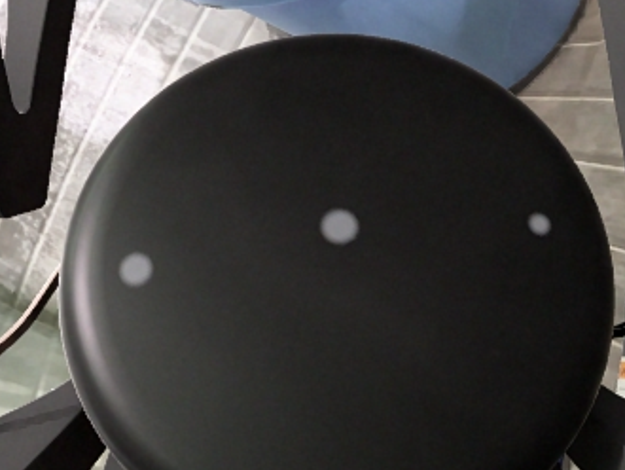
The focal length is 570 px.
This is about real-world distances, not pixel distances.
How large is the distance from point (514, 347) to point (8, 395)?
1.931ft

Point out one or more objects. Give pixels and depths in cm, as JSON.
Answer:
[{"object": "black cylinder", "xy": [411, 294], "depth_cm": 5.7}]

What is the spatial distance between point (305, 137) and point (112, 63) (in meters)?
0.71

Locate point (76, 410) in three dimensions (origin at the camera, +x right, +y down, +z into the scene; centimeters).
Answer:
(-3.1, 2.4, 7.1)

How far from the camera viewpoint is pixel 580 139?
463 mm

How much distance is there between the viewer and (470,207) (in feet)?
0.20

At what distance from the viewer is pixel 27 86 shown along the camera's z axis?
7.8 cm

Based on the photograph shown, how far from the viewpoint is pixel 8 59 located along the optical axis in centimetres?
7.9

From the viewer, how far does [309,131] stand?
2.54 inches

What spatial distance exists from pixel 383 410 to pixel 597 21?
56.5 cm

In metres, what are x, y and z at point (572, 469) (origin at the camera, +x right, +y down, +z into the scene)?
(0.173, 0.166, 0.346)

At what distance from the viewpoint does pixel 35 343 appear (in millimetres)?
666

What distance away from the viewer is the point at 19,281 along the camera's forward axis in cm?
71.5

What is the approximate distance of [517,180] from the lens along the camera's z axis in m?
0.06

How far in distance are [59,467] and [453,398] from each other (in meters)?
0.05
